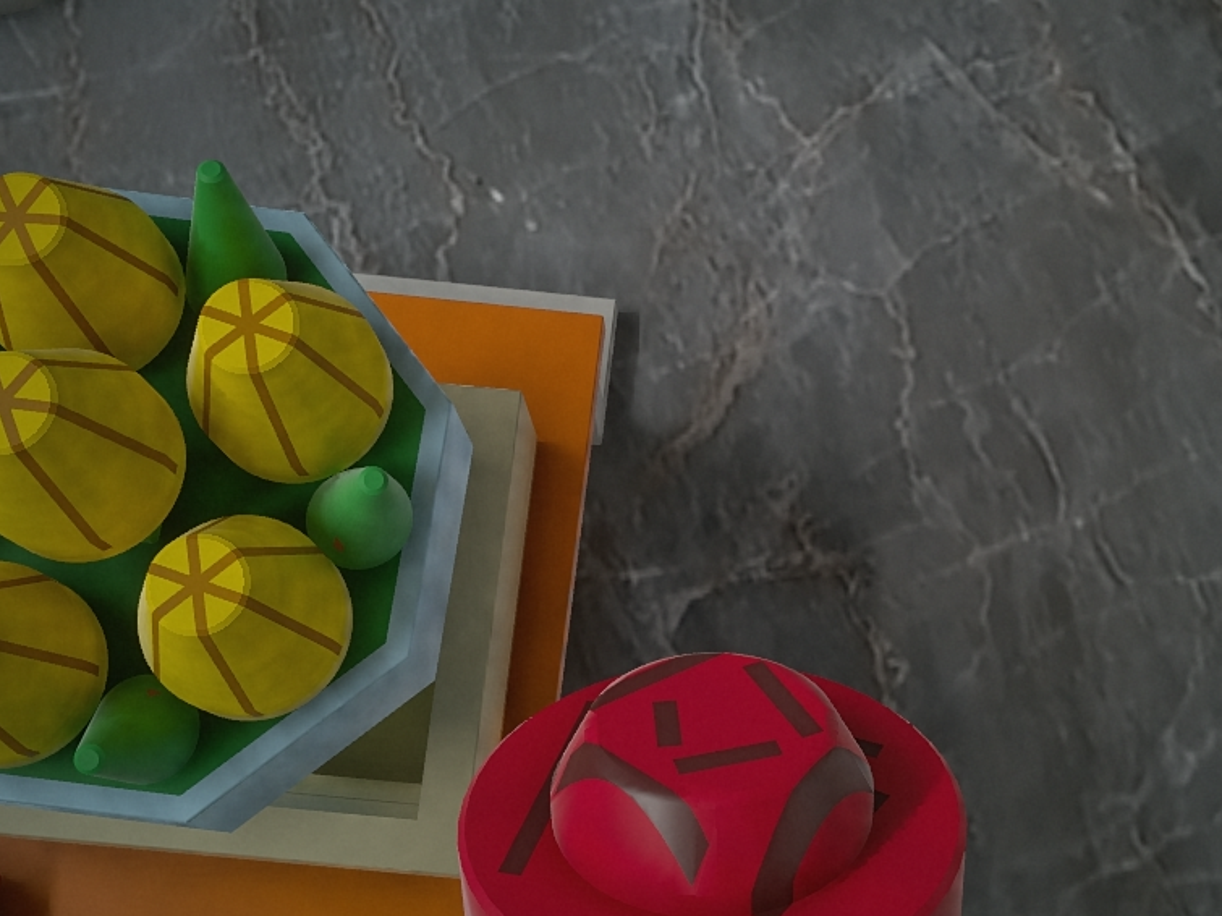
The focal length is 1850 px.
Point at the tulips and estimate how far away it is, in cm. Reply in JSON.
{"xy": [301, 497], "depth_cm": 14.7}
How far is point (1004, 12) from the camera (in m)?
0.276
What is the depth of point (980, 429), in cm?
26.0
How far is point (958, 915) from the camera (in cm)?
6.9
